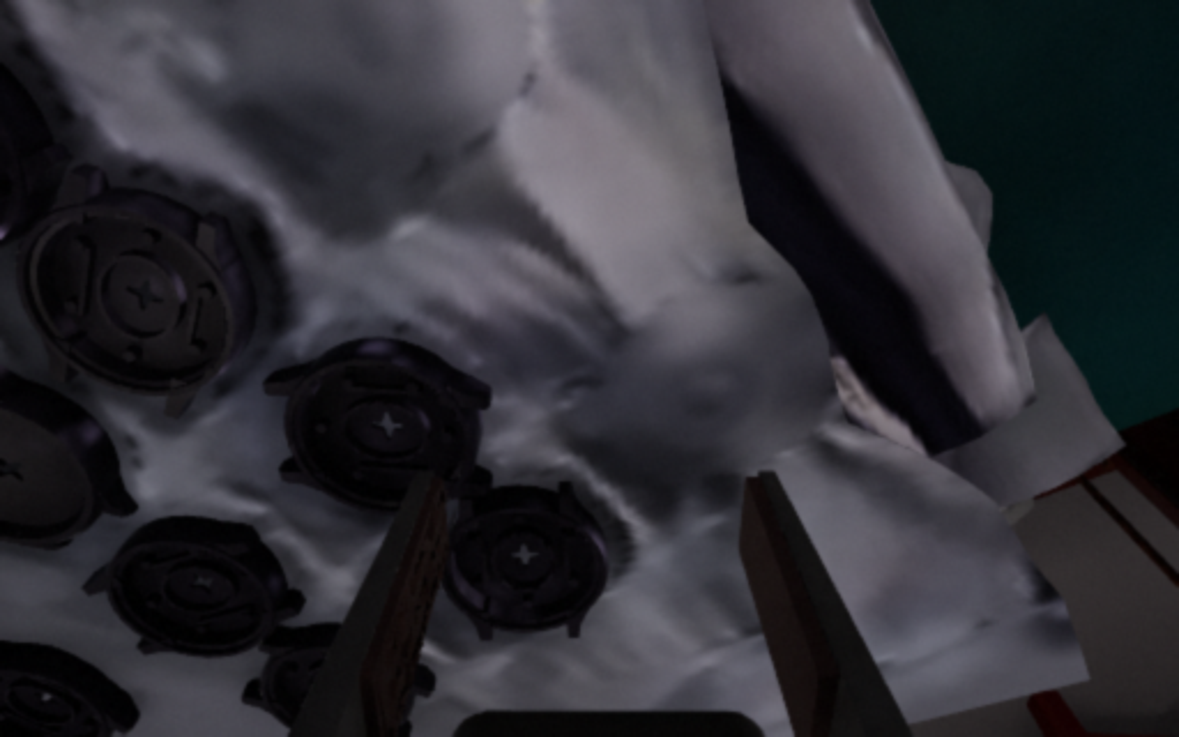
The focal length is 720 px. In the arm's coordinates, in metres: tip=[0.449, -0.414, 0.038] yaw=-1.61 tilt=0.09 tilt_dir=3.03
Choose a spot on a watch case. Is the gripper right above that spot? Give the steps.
Watch case: at (560, 597)
Spot straight below the gripper: (595, 424)
Offset right in the image ~ -0.010 m
Offset up in the image ~ -0.060 m
Image right, in the arm's axes = (cos(yaw), sin(yaw)) = (cos(-1.61), sin(-1.61)) = (-0.039, -0.999)
Image up, in the arm's axes = (-sin(yaw), cos(yaw)) = (0.999, -0.039)
Move = offset right * image right + offset up * image up = -0.010 * (-0.039, -0.999) + (-0.060) * (0.999, -0.039) = (-0.060, 0.012) m
Target = tip + move = (0.449, -0.414) + (-0.060, 0.012) = (0.389, -0.402) m
Distance to move = sqrt((-0.060)**2 + 0.012**2) = 0.061 m
Lined up (within 0.02 m)? 0.061 >= 0.02, so no
